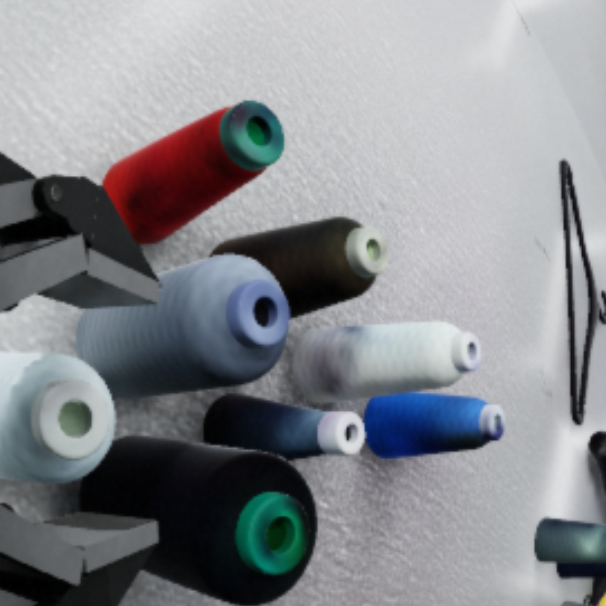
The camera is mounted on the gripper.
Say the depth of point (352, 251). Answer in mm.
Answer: 256 mm
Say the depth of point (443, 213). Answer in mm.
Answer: 510 mm
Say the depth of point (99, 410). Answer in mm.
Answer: 161 mm
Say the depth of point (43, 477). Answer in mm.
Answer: 157 mm
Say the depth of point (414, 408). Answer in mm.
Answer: 368 mm
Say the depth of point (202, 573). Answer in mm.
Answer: 174 mm
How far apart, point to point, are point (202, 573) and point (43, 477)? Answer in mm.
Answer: 62 mm
